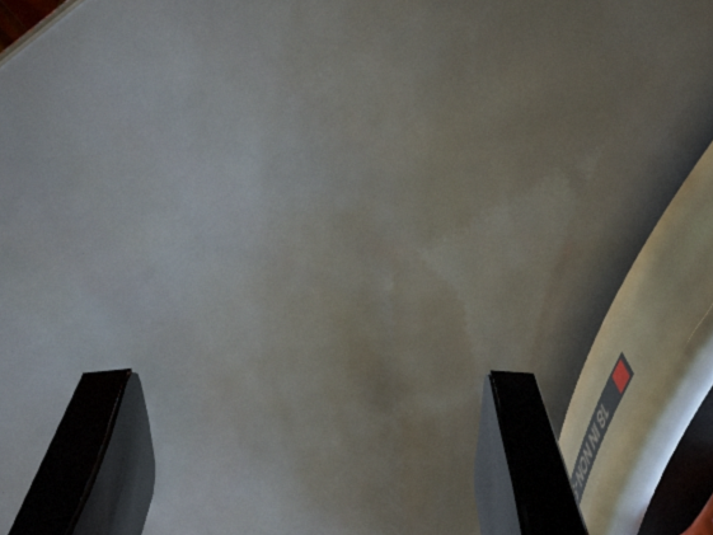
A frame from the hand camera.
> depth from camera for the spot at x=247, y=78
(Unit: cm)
I'd say 14.8 cm.
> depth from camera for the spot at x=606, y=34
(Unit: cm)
I'd say 14.3 cm.
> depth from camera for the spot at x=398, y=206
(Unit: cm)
I'd say 16.3 cm.
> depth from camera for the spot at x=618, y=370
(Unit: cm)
I'd say 15.8 cm.
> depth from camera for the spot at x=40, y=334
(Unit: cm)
I'd say 18.2 cm.
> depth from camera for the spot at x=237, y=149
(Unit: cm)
I'd say 15.6 cm.
